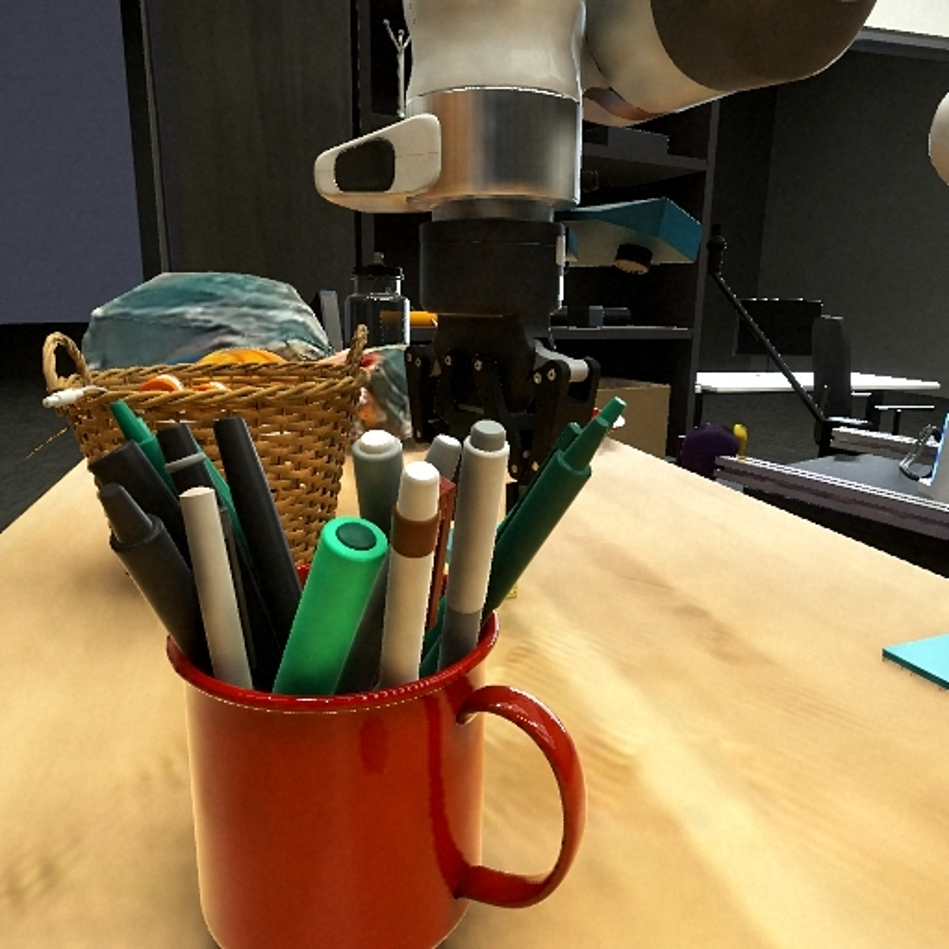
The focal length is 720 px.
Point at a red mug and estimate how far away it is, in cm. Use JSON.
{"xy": [301, 807], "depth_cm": 16.2}
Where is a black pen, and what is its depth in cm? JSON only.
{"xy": [158, 549], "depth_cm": 14.9}
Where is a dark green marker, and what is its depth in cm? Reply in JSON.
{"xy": [571, 460], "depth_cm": 15.9}
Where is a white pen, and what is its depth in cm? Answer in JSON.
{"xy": [206, 518], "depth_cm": 15.8}
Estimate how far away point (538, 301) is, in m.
0.356
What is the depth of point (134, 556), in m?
0.146
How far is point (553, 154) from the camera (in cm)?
33.6
